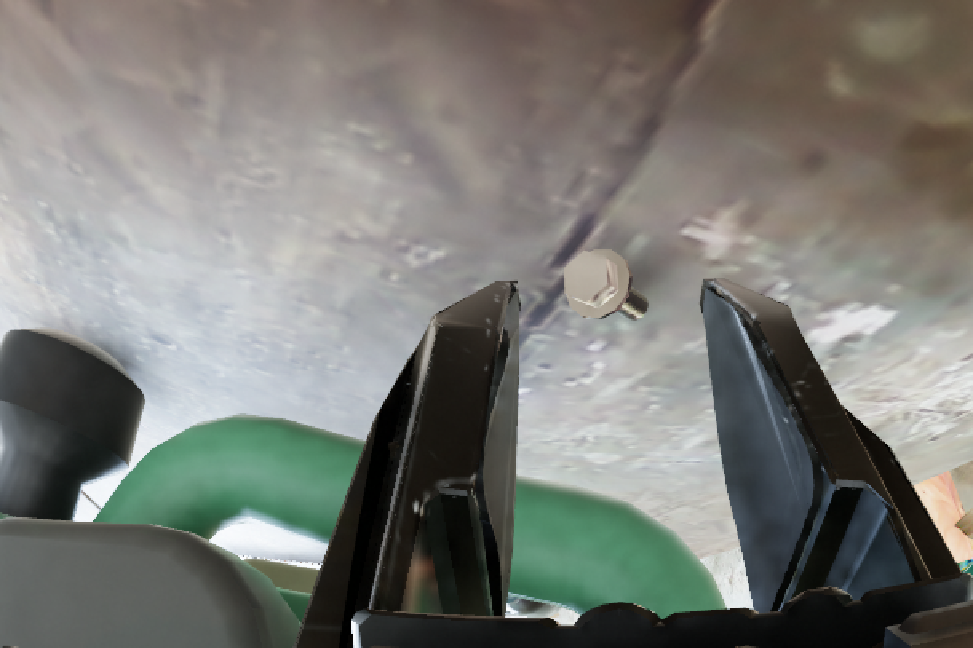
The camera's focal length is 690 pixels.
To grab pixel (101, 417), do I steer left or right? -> left
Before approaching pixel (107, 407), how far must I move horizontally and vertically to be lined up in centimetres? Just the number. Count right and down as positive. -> (-13.2, +5.6)
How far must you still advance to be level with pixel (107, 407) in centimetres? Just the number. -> 2.7
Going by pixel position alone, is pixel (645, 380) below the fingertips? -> yes
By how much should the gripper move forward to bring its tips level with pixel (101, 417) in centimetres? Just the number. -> 2.3
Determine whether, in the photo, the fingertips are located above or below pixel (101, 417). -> above
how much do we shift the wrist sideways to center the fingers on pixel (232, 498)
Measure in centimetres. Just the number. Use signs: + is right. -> -9.1
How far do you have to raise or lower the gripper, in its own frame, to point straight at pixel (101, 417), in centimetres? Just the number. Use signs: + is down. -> +5.7
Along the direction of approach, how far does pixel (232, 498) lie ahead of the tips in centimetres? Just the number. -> 1.3
